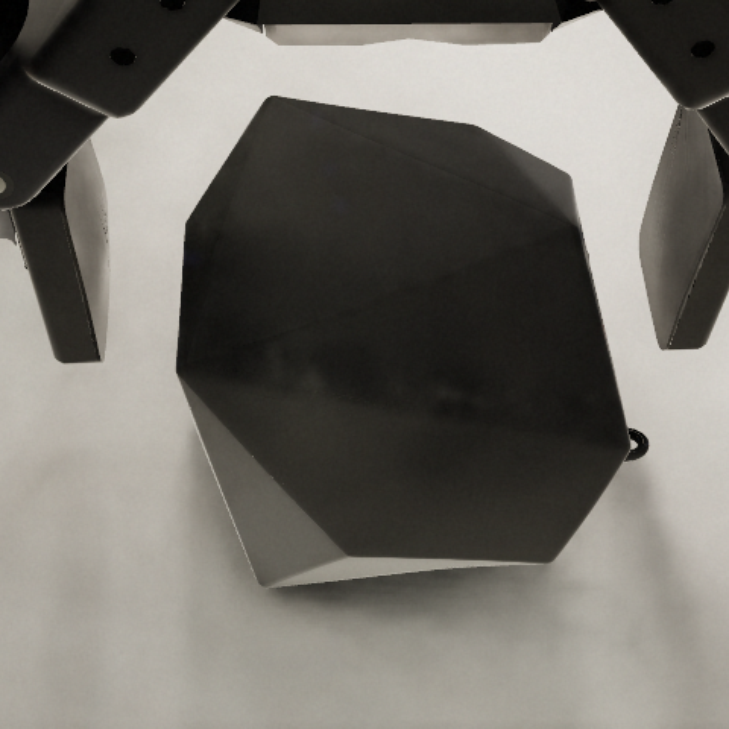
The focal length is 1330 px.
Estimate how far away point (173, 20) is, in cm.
12.9
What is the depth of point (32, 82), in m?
0.140
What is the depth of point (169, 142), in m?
0.254
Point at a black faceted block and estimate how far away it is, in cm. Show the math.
Location: (322, 290)
Endpoints: (386, 112), (427, 570)
Size in the image = √((427 - 386)² + (570 - 112)²) = 460 px
Real size ≈ 6.5 cm
Depth = focal length × real size / size in the image = 1330 × 6.5 / 460 = 18.8 cm
